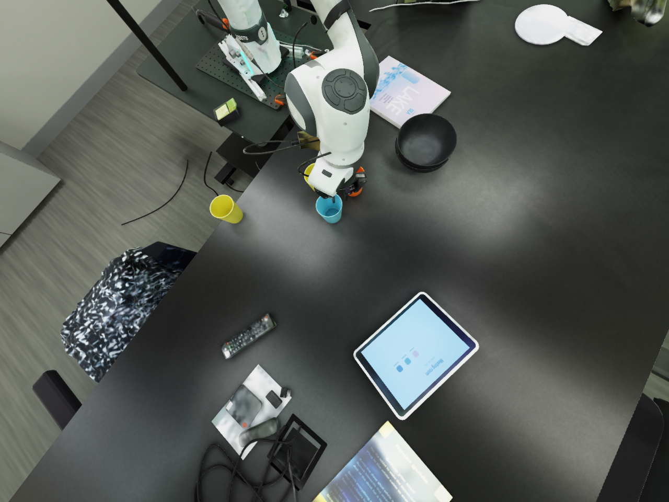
Query: Depth of the remote control at (x=234, y=349) from the viewer? I need it in cm.
Result: approx. 70.1 cm
Query: I want to know how far the white paper at (x=260, y=383) is from the camera. I need it in cm.
Result: approx. 69.0 cm
Query: Pixel (x=412, y=485) or the white disc at (x=555, y=25): which one is nearer the camera?
Result: pixel (x=412, y=485)
Query: Measure how far the white tablet at (x=425, y=330) and the remote control at (x=234, y=349) are from each other. I need it in cm.
Result: approx. 53.2 cm
